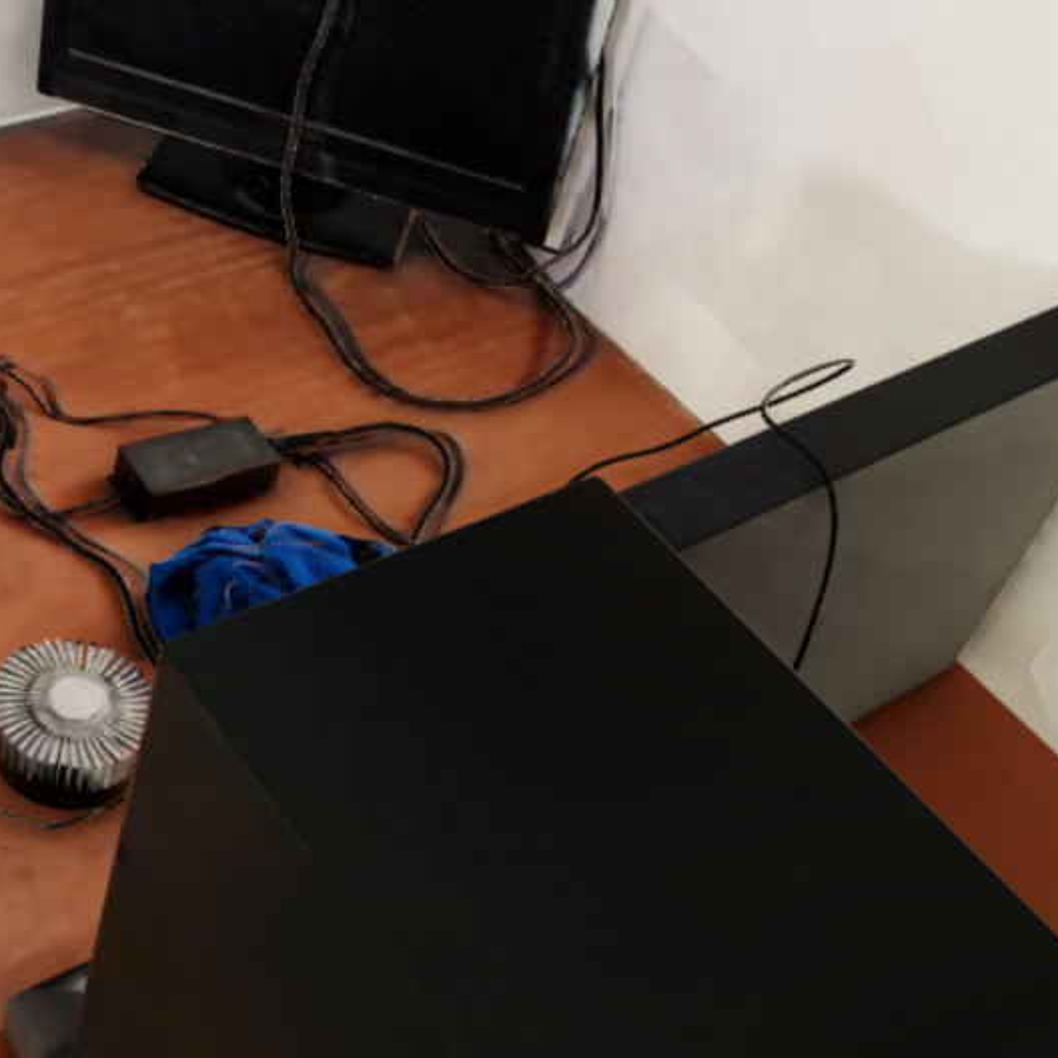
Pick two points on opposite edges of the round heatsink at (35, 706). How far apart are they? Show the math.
Physical span ≈ 10.1 cm
Opposite edges: (0, 813), (58, 639)
Span in pixels = √((58 - 0)² + (813 - 639)²) = 183 px
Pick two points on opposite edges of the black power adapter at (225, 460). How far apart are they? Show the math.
Physical span ≈ 5.1 cm
Opposite edges: (216, 423), (235, 498)
Span in pixels = √((235 - 216)² + (498 - 423)²) = 77 px
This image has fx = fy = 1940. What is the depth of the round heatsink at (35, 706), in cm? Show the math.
Distance = focal length × physical span / span in pixels = 1940 × 10.1 / 183 = 107.1 cm
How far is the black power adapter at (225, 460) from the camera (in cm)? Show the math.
Distance = focal length × physical span / span in pixels = 1940 × 5.1 / 77 = 128.5 cm
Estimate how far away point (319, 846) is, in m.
0.645
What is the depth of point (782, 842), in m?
0.682
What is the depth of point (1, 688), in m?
1.031
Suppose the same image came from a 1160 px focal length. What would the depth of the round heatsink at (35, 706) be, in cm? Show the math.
Distance = focal length × physical span / span in pixels = 1160 × 10.1 / 183 = 64.0 cm
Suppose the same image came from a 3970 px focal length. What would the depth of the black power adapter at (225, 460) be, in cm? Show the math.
Distance = focal length × physical span / span in pixels = 3970 × 5.1 / 77 = 262.9 cm
